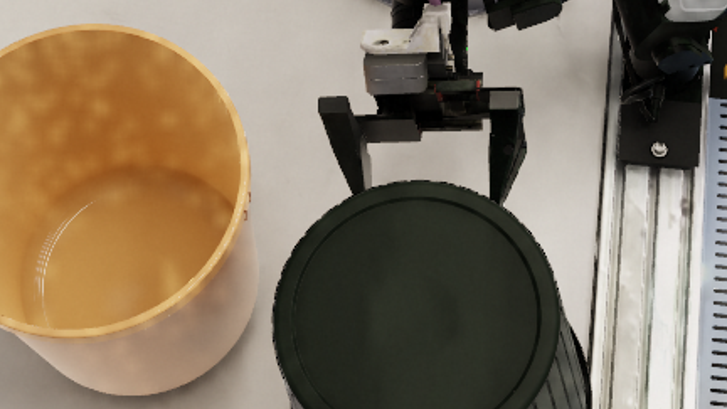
Can you tell if the spot at pixel (278, 192) is more than 3 feet away from the camera? Yep
distance from camera to the tan bin @ (110, 263)? Answer in feet. A rough figure will do. Write numbers in words. Five feet
the depth at the spot at pixel (692, 219)? Answer in feet. A rough figure will do. Write numbers in words. Five feet
Say how far the tan bin @ (110, 263) is from the spot at pixel (239, 197). Answer in feet. A rough figure will do. Write numbers in words. One foot
Tell me the distance from the viewpoint to the spot at pixel (236, 189). Answer in feet. A rough figure will do. Write numbers in words. Four feet
From the spot at pixel (10, 68), how far is the spot at pixel (278, 192)? Answer in feet. A rough figure will do. Write numbers in words. One foot
What's the distance from my viewpoint to the spot at pixel (615, 142)? Answer in feet. A rough figure will do. Write numbers in words. Five feet
